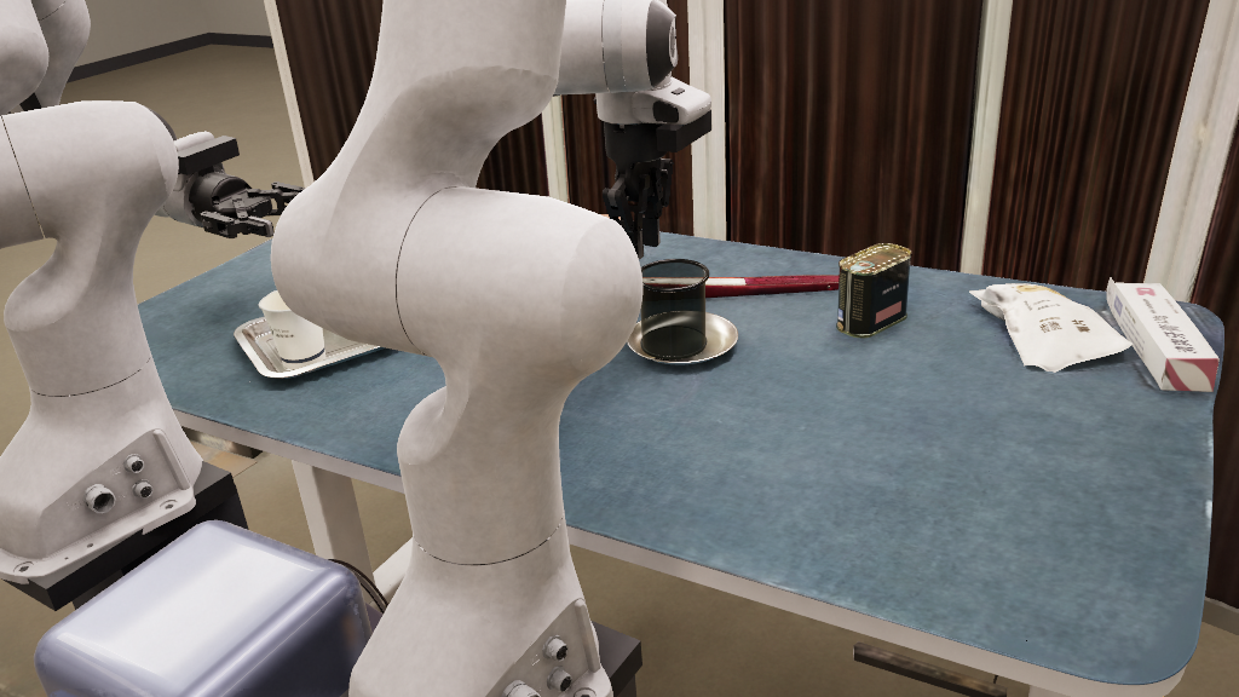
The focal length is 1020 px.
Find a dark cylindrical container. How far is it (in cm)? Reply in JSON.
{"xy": [670, 294], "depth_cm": 121.4}
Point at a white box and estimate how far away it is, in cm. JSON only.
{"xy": [1167, 334], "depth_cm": 115.4}
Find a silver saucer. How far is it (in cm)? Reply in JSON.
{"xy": [727, 332], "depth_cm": 130.1}
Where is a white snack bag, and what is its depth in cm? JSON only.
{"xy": [1083, 335], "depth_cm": 119.5}
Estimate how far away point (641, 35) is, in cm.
102.7
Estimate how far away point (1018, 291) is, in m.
1.278
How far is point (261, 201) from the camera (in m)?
1.400
